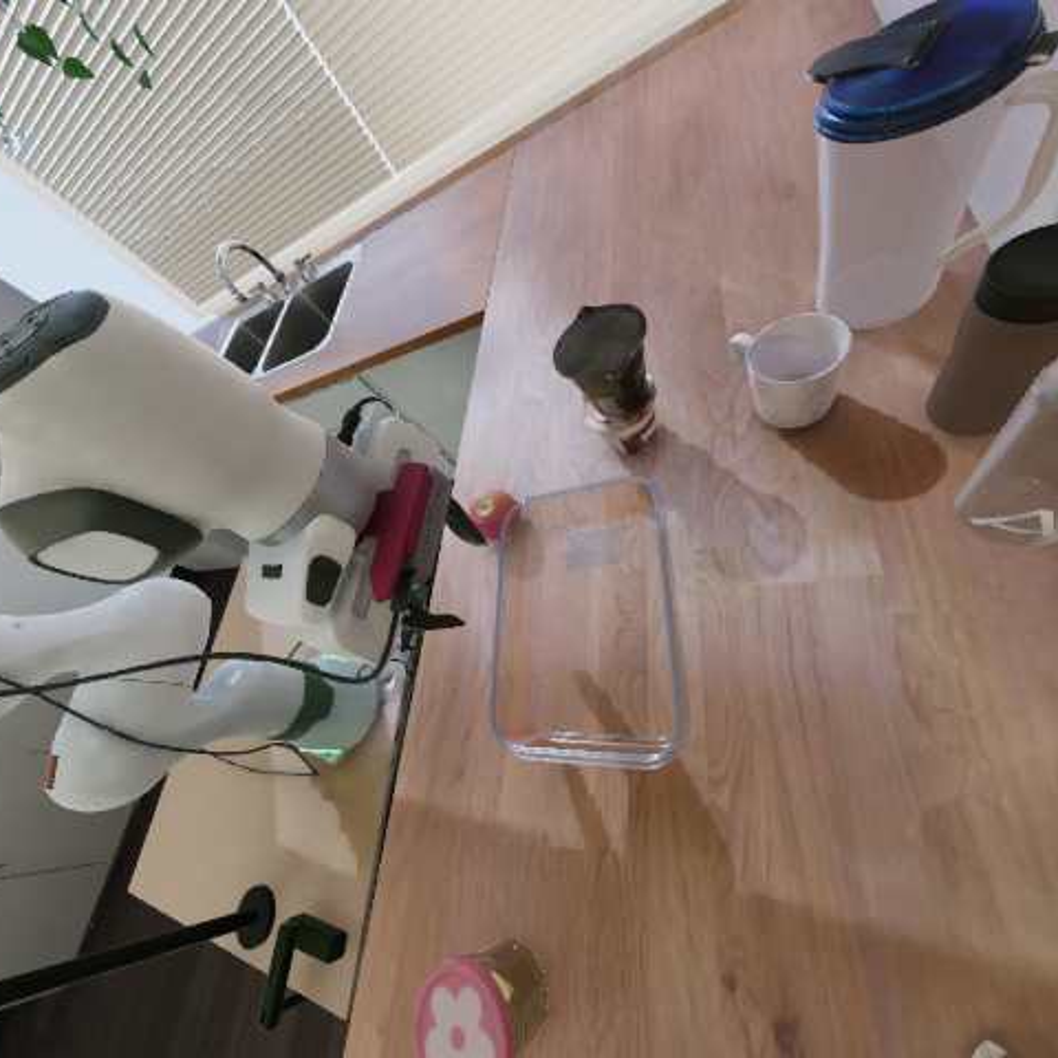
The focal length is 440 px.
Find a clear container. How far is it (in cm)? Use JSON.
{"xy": [591, 556], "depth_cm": 53.1}
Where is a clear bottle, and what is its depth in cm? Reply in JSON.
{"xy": [1028, 492], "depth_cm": 29.4}
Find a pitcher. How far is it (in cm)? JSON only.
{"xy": [884, 219], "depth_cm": 37.9}
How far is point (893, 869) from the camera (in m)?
0.316
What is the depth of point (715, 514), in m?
0.481
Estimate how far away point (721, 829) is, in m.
0.371
